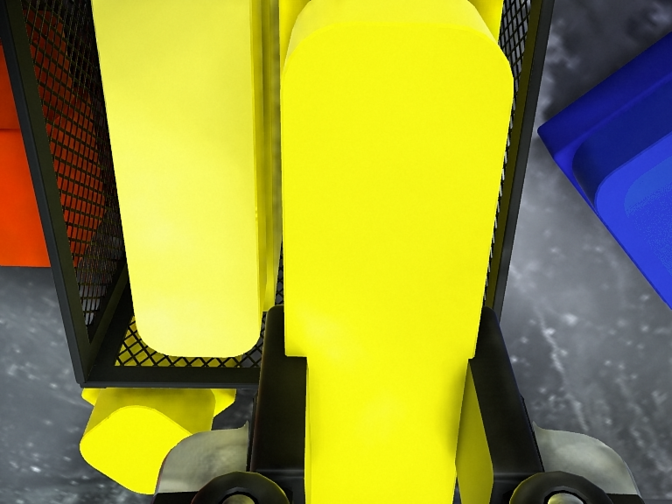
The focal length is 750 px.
Q: Which direction and how far sideways to align the fingertips with the black mesh basket at (x=112, y=318)?
A: The side offset from the fingertips to the black mesh basket at (x=112, y=318) works out to 6.7 cm left.
Q: Camera distance of the black mesh basket at (x=112, y=318)?
A: From the viewpoint of this photo, the black mesh basket at (x=112, y=318) is 20.0 cm away.
